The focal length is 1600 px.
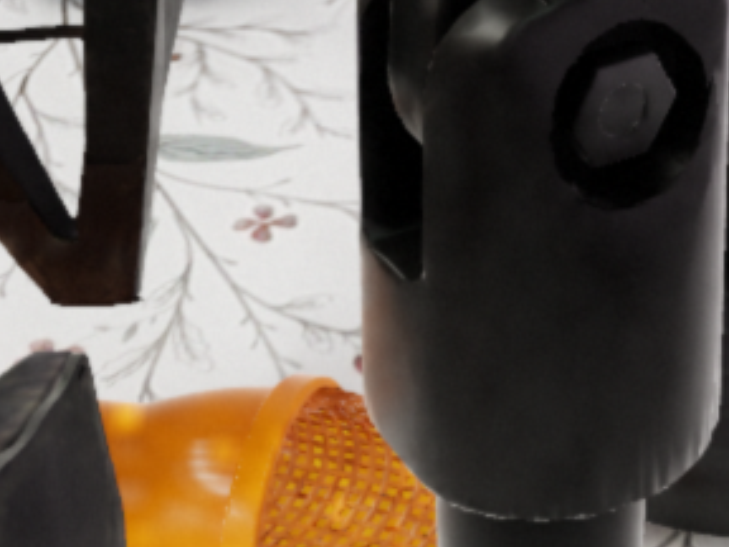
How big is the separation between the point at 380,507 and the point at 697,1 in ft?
0.479

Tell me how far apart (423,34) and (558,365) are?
22 mm

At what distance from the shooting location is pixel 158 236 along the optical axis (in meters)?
0.365

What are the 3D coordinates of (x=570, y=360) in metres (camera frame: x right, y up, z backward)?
(0.013, -0.005, -0.099)

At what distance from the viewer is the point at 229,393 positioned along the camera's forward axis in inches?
9.74

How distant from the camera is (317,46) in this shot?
0.436 m

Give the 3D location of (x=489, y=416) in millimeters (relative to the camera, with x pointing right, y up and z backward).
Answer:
(8, -9, -102)

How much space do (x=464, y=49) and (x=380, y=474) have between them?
0.485 ft

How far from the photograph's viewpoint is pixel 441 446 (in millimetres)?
105

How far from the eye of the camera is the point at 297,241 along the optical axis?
0.361m

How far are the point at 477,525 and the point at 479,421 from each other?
0.016 m

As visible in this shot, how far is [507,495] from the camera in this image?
10.5cm

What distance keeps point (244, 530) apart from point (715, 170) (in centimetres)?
14.1

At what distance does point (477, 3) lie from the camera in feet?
0.297

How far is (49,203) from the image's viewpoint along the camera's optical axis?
0.273 metres

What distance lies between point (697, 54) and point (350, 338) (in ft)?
0.788

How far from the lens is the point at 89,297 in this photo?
0.276 metres

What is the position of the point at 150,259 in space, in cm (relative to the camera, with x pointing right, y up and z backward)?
(-4.7, 0.3, -35.8)
